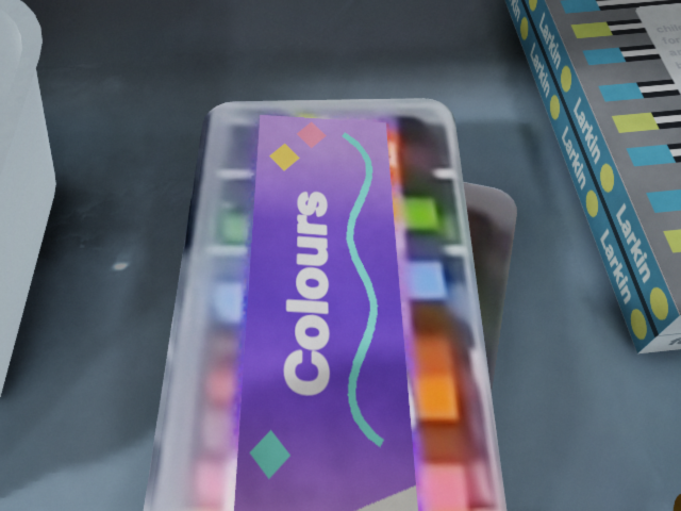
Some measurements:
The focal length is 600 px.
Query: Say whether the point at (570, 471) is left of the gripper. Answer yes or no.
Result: no
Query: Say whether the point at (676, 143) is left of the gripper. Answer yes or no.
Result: no
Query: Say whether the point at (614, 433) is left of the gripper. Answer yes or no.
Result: no
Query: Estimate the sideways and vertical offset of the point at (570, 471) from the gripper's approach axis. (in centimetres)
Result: 7.2 centimeters right, then 5.8 centimeters down
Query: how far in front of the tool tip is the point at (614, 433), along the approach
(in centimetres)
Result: about 8.9 centimeters
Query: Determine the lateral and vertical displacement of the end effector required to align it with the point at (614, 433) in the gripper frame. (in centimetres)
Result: 8.9 centimeters right, then 5.1 centimeters down
